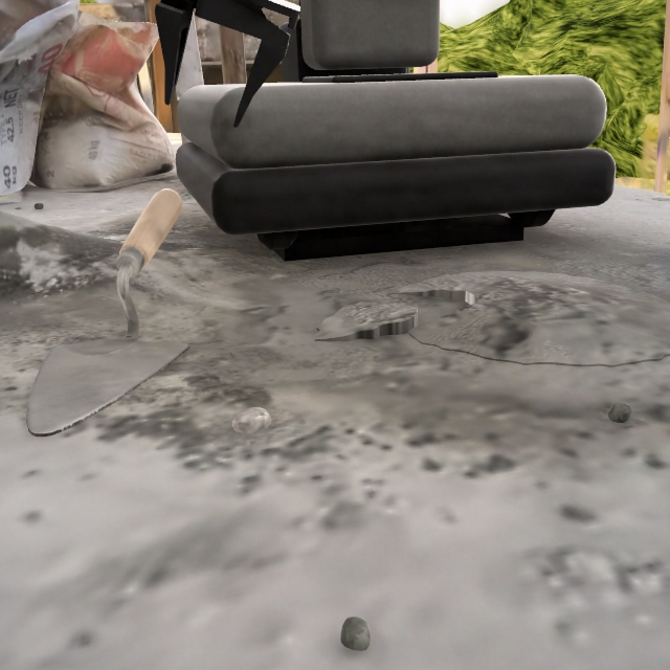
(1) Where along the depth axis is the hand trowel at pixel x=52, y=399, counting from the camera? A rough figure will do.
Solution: 0.5 metres
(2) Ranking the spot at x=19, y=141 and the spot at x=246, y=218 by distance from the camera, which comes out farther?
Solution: the spot at x=19, y=141
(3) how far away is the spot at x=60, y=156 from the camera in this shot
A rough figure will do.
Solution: 1.6 metres
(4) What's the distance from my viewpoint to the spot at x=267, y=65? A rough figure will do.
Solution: 0.6 metres
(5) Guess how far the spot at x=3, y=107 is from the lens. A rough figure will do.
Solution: 1.4 metres
